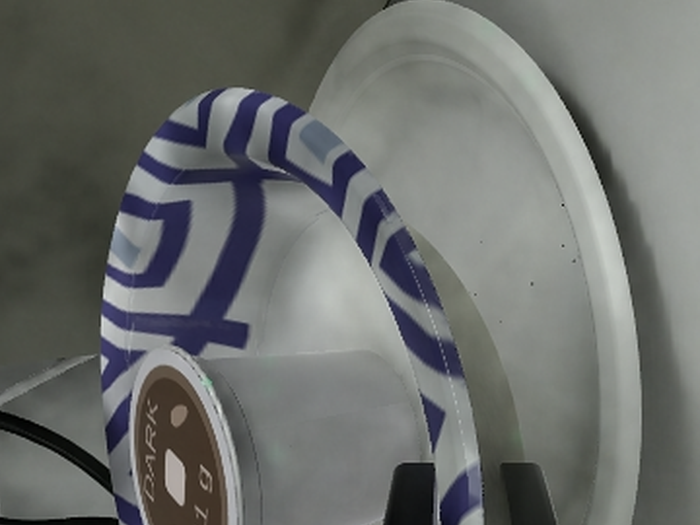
| the spot at [459, 457] depth value | 155 millimeters |
| the spot at [362, 345] depth value | 234 millimeters |
| the spot at [249, 222] depth value | 247 millimeters |
